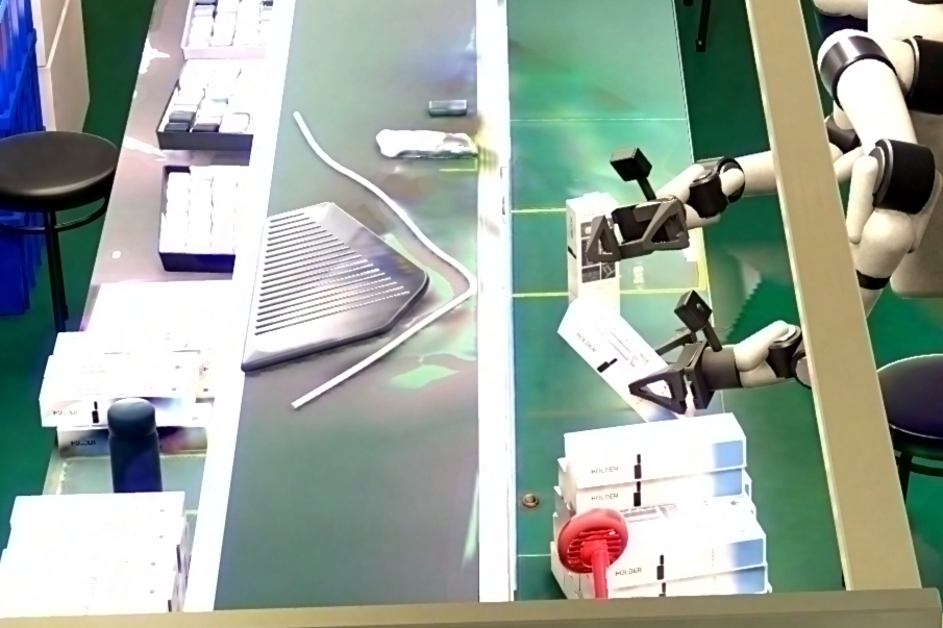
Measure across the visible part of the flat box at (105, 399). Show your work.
Physical size: about 20.9 cm
Endpoints: (39, 402), (194, 397)
Apparent size = sqrt((194 - 39)^2 + (402 - 397)^2) = 155 px
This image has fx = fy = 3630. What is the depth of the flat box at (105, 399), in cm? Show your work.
Depth = focal length * physical size / apparent size = 3630 * 20.9 / 155 = 489.5 cm
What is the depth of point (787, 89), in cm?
335.6
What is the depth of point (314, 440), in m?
4.233
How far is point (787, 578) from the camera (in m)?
6.018
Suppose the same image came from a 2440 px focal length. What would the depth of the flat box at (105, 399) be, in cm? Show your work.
Depth = focal length * physical size / apparent size = 2440 * 20.9 / 155 = 329.0 cm
